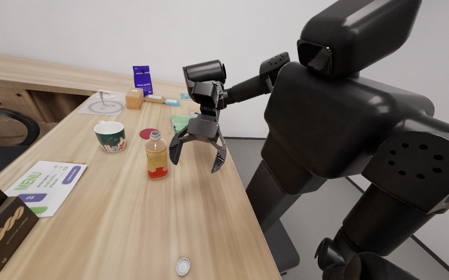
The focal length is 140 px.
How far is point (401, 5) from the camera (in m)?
0.225
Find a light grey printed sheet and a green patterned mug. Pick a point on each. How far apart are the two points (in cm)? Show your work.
Light grey printed sheet: at (100, 106), depth ≈ 80.2 cm
Green patterned mug: at (111, 136), depth ≈ 52.3 cm
Offset across the image ≈ 33.5 cm
Depth offset = 80.2 - 52.3 = 27.9 cm
Straight-line distance = sqrt(offset across the image^2 + depth offset^2) = sqrt(33.5^2 + 27.9^2) = 43.6 cm
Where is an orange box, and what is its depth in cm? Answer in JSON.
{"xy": [137, 100], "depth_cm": 83.2}
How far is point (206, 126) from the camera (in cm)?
36.8
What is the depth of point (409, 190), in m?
0.214
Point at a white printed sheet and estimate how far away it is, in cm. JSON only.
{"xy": [39, 182], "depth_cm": 42.0}
